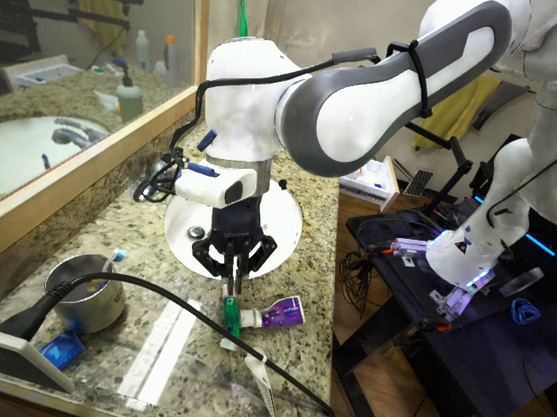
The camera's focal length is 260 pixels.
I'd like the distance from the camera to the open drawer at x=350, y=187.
about 106.9 cm
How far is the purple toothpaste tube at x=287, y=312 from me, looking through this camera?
about 48.6 cm
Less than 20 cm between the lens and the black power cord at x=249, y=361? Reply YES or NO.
NO
